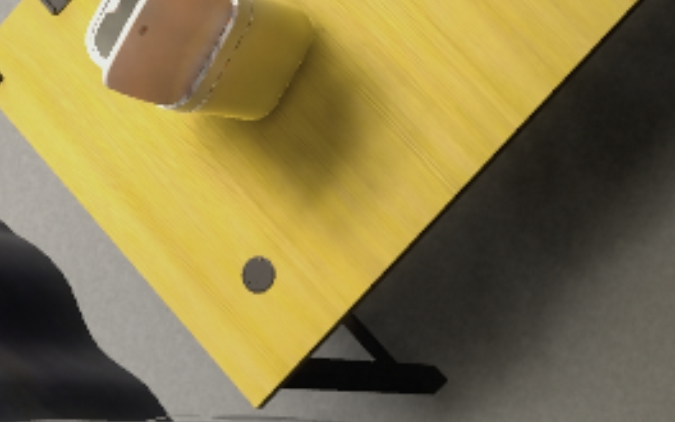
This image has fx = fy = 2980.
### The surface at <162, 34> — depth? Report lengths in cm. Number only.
438

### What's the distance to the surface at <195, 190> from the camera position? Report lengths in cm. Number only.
480

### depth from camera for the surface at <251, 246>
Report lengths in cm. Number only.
475

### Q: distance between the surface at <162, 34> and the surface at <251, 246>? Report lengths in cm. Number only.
50

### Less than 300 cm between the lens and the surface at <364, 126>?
No

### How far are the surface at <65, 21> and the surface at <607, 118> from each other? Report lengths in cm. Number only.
101

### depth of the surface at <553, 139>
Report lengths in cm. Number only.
535

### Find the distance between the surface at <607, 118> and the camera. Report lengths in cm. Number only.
531

